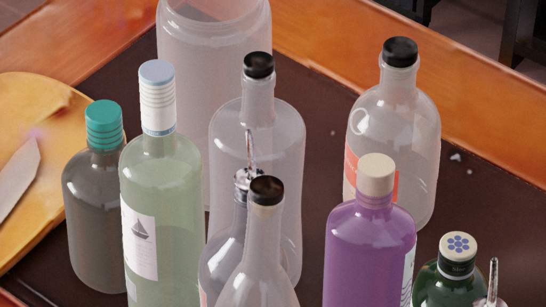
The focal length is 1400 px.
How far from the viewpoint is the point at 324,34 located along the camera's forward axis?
5.502 ft

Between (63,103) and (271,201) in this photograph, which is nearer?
(271,201)

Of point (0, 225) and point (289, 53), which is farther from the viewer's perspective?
point (289, 53)

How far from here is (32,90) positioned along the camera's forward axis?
1580mm

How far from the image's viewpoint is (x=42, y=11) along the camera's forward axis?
1.71m

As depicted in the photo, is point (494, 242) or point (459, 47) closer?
point (494, 242)

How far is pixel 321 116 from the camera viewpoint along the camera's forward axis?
1.58m

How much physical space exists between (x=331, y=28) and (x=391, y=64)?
373 mm

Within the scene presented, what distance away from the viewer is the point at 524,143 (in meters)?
1.54

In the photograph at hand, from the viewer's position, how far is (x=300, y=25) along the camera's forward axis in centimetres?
168.8

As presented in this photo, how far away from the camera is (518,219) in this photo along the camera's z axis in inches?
57.92

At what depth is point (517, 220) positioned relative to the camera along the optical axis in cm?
147.1

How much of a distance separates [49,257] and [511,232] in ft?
1.57

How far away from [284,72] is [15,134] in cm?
32.1

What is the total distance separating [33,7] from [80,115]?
4.004 feet

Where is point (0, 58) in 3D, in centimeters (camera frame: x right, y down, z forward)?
(-32.1, -11.2, 164.7)

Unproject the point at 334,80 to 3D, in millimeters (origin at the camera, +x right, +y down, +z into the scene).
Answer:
(71, -85, 1619)

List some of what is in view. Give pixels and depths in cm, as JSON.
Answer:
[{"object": "purple bottle", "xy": [351, 272], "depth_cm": 124.5}, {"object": "steel knife", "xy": [23, 171], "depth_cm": 148.3}]
